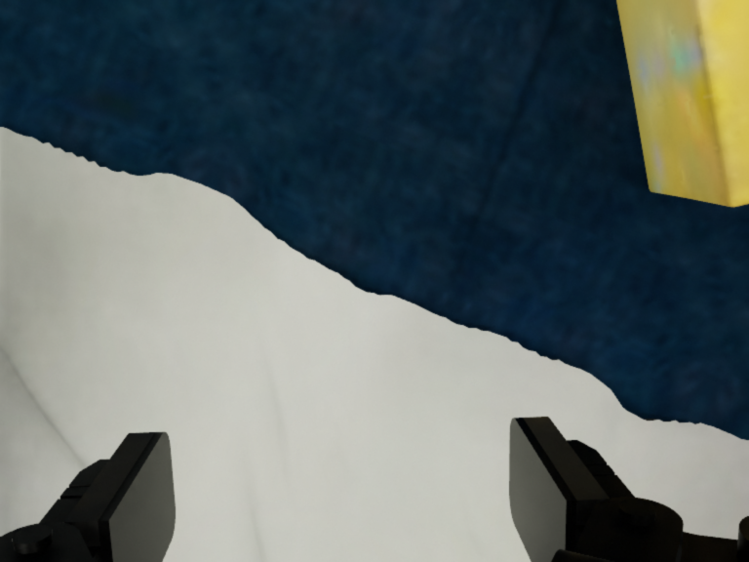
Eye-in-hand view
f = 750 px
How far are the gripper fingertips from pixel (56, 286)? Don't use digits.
seventeen centimetres
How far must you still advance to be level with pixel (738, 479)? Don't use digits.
twelve centimetres
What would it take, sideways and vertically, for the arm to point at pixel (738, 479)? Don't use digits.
right fifteen centimetres, down six centimetres
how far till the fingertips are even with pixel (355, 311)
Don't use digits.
thirteen centimetres
